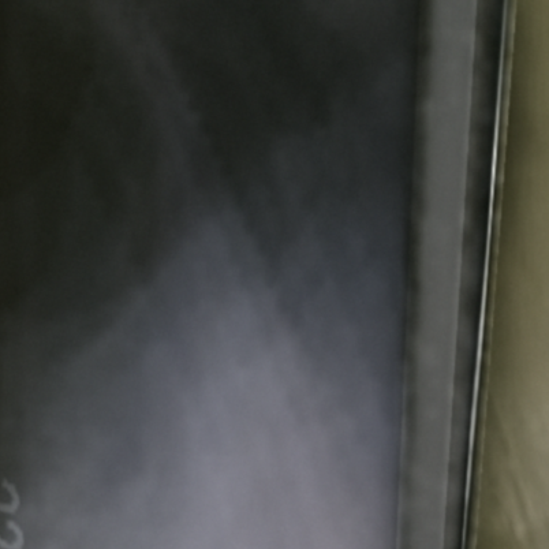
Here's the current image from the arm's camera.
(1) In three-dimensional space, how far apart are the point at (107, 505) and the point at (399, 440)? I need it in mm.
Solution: 35 millimeters
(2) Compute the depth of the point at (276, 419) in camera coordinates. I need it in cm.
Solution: 10.9 centimeters
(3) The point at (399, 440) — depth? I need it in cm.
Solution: 10.6 centimeters
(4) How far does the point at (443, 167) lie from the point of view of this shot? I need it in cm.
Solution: 9.1 centimeters
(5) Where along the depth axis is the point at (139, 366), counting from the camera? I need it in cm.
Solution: 11.1 centimeters
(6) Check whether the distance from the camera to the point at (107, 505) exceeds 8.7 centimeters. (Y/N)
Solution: Y
